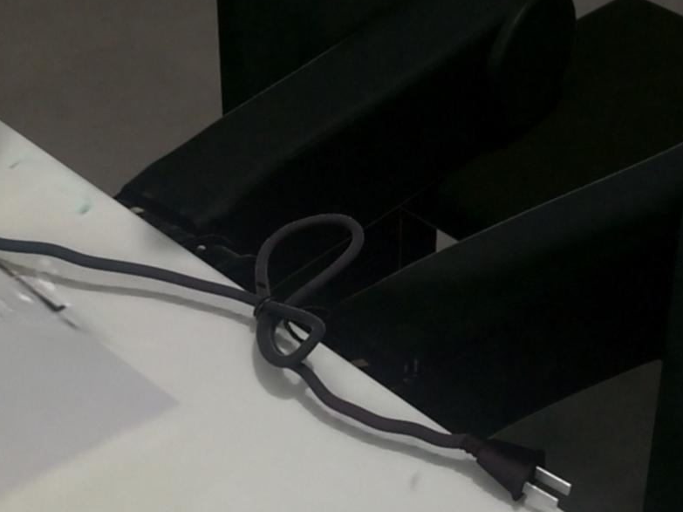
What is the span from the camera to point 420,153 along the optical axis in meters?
1.48

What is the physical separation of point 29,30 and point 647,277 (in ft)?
5.20

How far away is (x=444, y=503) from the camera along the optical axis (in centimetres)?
79.4

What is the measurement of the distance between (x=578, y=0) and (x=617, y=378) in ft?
2.91

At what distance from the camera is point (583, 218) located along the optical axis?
127.2 cm

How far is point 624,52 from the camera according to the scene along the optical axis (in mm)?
1687

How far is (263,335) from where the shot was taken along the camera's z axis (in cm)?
86.7

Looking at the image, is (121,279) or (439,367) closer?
(121,279)

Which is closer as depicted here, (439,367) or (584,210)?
(439,367)

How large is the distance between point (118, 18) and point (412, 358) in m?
1.61

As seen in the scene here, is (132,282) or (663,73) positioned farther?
(663,73)

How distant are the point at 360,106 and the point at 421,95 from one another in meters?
0.07

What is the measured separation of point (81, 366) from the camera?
87.0 centimetres

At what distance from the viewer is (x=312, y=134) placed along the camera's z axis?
1.38m

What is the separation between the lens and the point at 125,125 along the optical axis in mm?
2447

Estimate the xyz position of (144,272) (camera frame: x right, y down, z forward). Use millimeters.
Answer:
(-100, 8, 907)

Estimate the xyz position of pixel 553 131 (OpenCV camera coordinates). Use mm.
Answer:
(187, -110, 1577)
